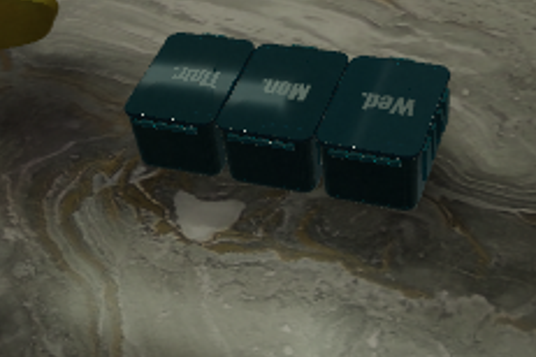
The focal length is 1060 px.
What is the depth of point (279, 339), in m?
0.269
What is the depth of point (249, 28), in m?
0.363
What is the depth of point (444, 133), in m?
0.311
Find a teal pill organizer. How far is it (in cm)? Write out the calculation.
Location: (184, 112)
Endpoints: (137, 87), (440, 141)
Apparent span = √((440 - 137)² + (141 - 87)²) = 308 px
Actual span ≈ 8.8 cm
Distance from the camera = focal length · actual span / apparent span = 1060 · 8.8 / 308 = 30.3 cm
